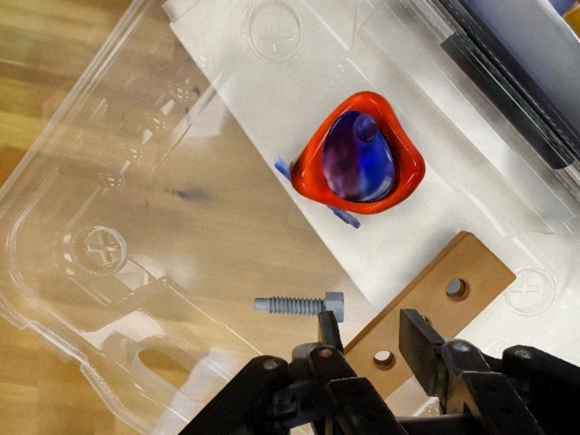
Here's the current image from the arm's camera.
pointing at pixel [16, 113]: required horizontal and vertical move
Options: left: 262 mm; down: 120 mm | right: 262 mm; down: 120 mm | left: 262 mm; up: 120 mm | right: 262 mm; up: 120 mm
left: 262 mm; up: 120 mm
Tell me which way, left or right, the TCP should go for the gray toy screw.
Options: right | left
left
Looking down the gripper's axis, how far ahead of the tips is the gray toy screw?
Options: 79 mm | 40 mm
40 mm
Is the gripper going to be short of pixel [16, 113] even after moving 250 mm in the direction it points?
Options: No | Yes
No
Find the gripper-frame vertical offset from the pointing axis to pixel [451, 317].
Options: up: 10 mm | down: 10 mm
down: 10 mm
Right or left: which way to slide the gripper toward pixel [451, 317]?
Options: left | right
right
